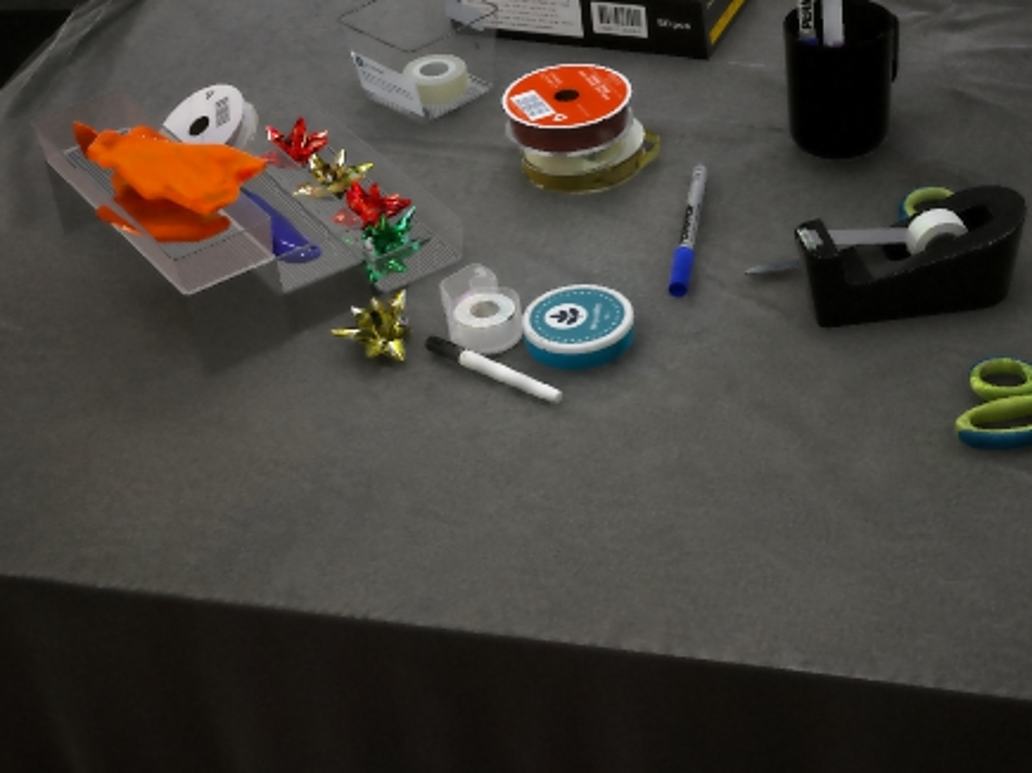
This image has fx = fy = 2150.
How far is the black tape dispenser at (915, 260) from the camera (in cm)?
146.2
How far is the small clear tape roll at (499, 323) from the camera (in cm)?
159.0
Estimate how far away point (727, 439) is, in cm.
139.6
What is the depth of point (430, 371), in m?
1.488
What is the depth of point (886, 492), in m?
1.339
